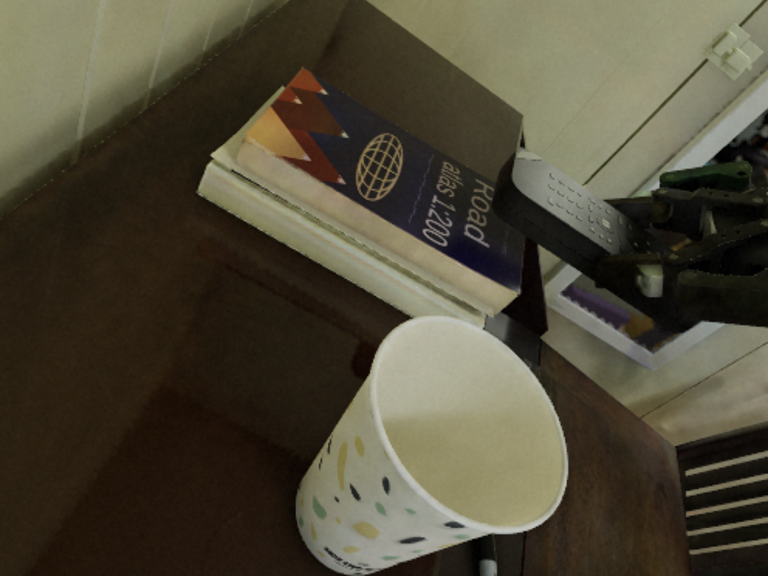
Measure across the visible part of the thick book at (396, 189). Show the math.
Real span ≈ 19.0 cm
Endpoints: (264, 113), (523, 263)
Span in the image = √((523 - 264)² + (263 - 113)²) = 299 px
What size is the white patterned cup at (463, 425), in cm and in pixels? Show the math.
Real span ≈ 10.8 cm
Endpoints: (309, 468), (550, 402)
Span in the image = √((550 - 309)² + (468 - 402)²) = 250 px
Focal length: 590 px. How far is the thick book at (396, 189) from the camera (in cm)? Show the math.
Depth = focal length · real span / span in the image = 590 · 19.0 / 299 = 37.5 cm
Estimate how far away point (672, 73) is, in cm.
103.9
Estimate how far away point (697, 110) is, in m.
1.071
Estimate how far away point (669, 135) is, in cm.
111.0
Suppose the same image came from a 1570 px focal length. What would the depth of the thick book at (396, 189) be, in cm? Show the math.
Depth = focal length · real span / span in the image = 1570 · 19.0 / 299 = 99.8 cm
